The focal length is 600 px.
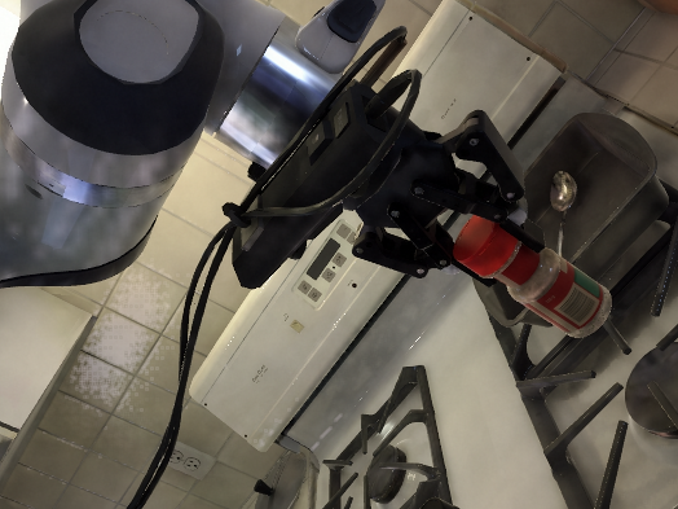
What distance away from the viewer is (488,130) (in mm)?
370

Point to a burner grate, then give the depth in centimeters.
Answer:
(563, 365), 63.5 centimeters

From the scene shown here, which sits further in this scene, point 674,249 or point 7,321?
point 7,321

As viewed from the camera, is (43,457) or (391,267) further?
(43,457)

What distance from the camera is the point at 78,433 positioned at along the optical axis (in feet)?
3.88

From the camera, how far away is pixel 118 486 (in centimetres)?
124.8

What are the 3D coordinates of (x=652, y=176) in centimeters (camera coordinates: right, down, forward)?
(28.2, -7.0, 54.5)

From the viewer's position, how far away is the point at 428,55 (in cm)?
77.9

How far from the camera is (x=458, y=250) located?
0.43 metres

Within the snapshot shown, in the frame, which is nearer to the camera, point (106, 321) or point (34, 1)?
point (34, 1)

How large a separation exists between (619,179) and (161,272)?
71.7 cm

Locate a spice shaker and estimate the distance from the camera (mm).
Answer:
(535, 280), 423 mm

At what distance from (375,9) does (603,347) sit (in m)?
0.46

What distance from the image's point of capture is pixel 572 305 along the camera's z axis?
43.0 centimetres

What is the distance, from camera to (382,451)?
2.944 feet

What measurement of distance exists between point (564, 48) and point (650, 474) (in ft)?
1.97

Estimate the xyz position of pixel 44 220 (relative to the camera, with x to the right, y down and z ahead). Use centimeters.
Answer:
(-15.3, -1.7, 31.1)

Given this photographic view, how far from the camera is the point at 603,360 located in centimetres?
63.7

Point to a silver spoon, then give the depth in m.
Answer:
(564, 183), 0.741 m

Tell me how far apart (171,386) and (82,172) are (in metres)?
0.92
